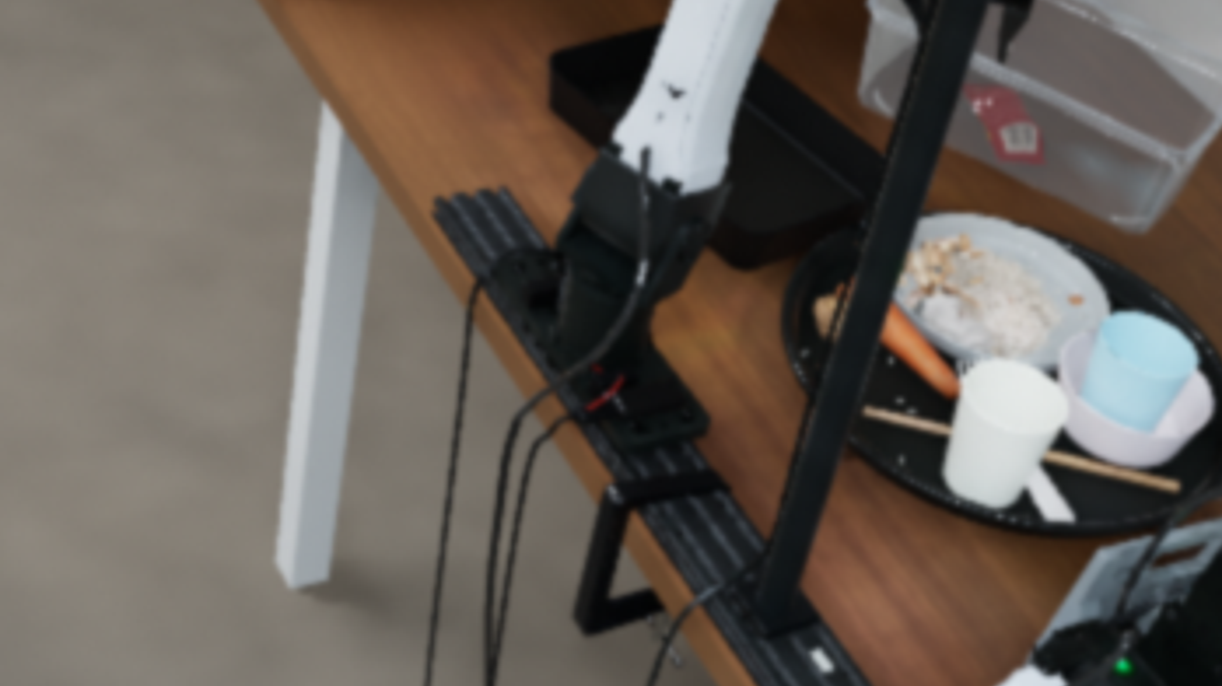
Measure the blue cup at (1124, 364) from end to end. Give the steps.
Real size: about 6.9 cm
Opposite edges: (1093, 349), (1179, 392)
Apparent size = sqrt((1179 - 1093)^2 + (392 - 349)^2) = 96 px
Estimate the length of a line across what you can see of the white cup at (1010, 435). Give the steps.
Real size: about 7.0 cm
Opposite edges: (952, 421), (1050, 445)
Apparent size = sqrt((1050 - 952)^2 + (445 - 421)^2) = 101 px
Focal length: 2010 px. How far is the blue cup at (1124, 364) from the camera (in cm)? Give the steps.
Depth = focal length * real size / apparent size = 2010 * 6.9 / 96 = 144.5 cm
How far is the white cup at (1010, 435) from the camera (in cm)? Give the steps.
Depth = focal length * real size / apparent size = 2010 * 7.0 / 101 = 139.3 cm
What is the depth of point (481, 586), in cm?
223.6
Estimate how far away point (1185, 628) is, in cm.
100.5
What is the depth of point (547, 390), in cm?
134.3
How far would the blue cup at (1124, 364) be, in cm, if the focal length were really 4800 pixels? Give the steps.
Depth = focal length * real size / apparent size = 4800 * 6.9 / 96 = 345.0 cm
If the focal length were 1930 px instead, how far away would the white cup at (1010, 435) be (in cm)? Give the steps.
Depth = focal length * real size / apparent size = 1930 * 7.0 / 101 = 133.8 cm
